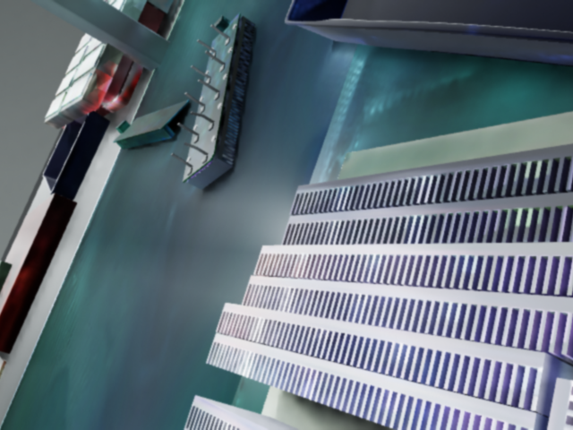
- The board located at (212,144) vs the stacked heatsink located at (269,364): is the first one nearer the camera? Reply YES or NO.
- NO
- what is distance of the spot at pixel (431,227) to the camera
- 196 millimetres
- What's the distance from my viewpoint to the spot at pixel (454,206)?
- 190 millimetres
